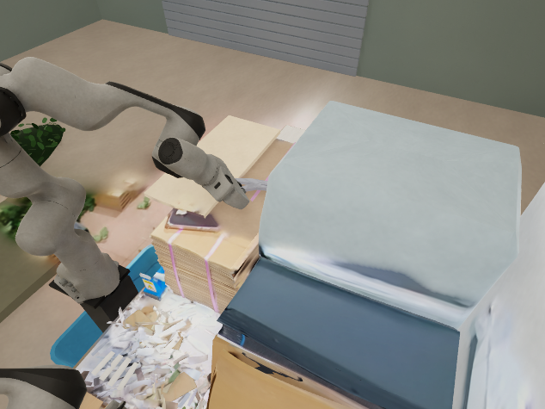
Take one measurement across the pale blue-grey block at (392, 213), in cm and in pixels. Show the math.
Physical size ≈ 52.7 cm
Endpoints: (267, 183), (519, 245)
Size in pixels = √((519 − 267)² + (245 − 183)²) = 260 px
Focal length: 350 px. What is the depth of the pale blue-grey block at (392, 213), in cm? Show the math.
Depth = focal length × physical size / size in pixels = 350 × 52.7 / 260 = 70.9 cm
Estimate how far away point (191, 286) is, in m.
1.131
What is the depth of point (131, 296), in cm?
132.4
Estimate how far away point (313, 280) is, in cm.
89.5
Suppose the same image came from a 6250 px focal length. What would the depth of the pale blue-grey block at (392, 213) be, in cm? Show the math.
Depth = focal length × physical size / size in pixels = 6250 × 52.7 / 260 = 1266.8 cm
